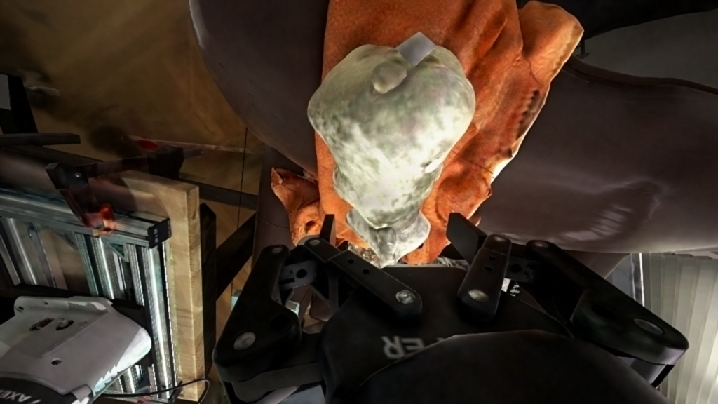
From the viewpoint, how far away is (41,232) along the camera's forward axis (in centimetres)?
35.5

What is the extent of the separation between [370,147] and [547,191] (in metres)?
0.265

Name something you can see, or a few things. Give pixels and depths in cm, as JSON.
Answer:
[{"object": "plush toy", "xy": [397, 111], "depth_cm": 10.4}]

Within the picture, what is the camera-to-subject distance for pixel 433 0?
153 millimetres

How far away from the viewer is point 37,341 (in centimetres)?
31.3

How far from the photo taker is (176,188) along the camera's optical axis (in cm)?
33.9

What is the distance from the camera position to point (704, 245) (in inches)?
11.06

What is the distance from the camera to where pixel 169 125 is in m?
1.002

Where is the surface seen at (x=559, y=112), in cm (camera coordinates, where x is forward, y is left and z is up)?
(20.9, -20.2, 9.0)

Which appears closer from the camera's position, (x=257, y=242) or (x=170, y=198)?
(x=170, y=198)

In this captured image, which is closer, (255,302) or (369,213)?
(255,302)

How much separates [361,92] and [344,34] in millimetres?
95

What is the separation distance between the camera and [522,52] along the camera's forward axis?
0.173 m

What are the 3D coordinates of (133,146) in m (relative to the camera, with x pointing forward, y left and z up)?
(1.039, 1.123, 0.274)

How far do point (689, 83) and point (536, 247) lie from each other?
1.057 feet

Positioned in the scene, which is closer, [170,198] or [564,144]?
[564,144]

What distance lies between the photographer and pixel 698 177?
0.217 meters

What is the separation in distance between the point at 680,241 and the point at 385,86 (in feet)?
1.473
